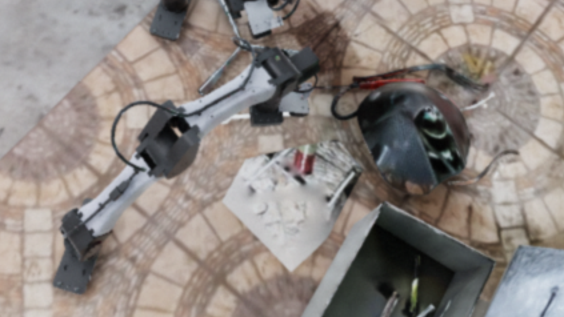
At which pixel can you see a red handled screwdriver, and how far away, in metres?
[380,83], 1.470 metres

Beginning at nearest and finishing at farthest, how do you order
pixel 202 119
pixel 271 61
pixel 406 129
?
1. pixel 202 119
2. pixel 271 61
3. pixel 406 129

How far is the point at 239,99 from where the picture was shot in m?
1.059

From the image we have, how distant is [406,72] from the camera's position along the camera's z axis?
150.8 centimetres

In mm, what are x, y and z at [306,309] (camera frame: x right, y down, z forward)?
(50, 322, 1307)

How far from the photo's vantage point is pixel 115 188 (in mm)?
1089

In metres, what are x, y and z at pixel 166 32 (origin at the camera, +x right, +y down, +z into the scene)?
(-0.278, -0.302, 1.437)

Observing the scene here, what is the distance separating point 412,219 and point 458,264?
0.530 feet

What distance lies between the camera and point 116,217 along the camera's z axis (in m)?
1.152

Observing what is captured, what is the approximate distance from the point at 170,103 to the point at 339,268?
47.1cm

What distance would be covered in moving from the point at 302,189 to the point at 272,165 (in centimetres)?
8.6

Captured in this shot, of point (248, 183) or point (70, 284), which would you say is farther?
point (248, 183)

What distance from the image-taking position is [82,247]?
1.146 meters

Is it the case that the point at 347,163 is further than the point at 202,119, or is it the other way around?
the point at 347,163

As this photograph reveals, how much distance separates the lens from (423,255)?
4.192 feet

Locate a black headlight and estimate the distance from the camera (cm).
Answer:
(418, 113), 131.9 cm

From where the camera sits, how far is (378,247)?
4.166ft

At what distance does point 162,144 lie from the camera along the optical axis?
1.052m

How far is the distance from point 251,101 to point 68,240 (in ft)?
1.555

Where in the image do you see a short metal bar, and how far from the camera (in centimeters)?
(395, 296), 123.2 centimeters
